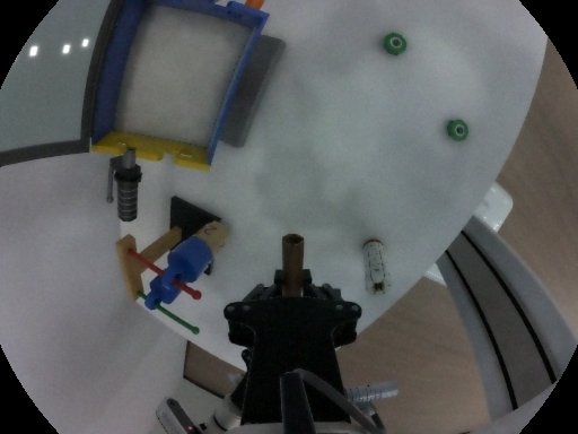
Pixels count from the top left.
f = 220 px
1. Can you tell me which is farther away, the rack located at column 184, row 218 or the collar located at column 454, row 133? Format: JSON
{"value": "rack"}
2. Estimate depth: pixel column 315, row 324. [inches] Format: JSON
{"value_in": 4.5}
3. Has the cap located at column 183, row 262 got more than 5 inches of space between it and the camera? Format: JSON
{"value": true}
4. camera to the octagonal cylinder located at column 375, row 272 distance pls
[inches] Format: JSON
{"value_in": 8.8}
5. Less than 5 inches between the lens and pixel column 171, row 413? Format: JSON
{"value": false}
6. What's the as-the-crow-flies distance from pixel column 315, row 324 to the collar located at column 454, row 133? [inches] Format: JSON
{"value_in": 10.1}
7. How far is the octagonal cylinder located at column 375, row 272 from the rack located at column 184, row 218? [inches] Format: JSON
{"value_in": 12.1}
